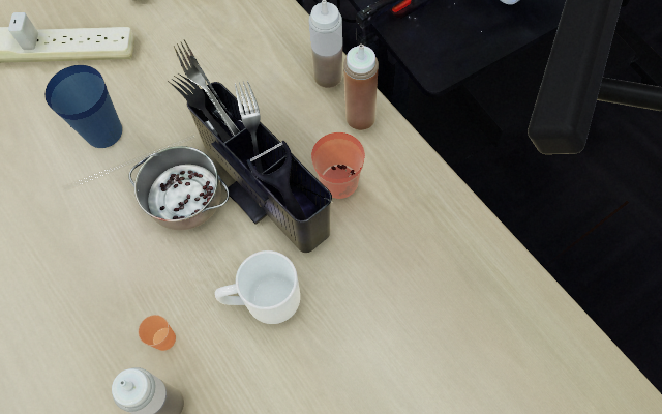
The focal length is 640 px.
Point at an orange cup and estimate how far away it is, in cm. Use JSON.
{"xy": [330, 155], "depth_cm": 94.8}
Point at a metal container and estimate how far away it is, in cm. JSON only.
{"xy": [146, 184], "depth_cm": 94.9}
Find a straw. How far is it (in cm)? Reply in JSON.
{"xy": [128, 164], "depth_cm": 97.9}
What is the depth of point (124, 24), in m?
1.102
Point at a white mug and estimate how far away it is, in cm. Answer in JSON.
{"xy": [258, 273], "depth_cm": 87.5}
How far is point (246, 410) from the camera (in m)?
0.830
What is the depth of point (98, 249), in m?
0.930
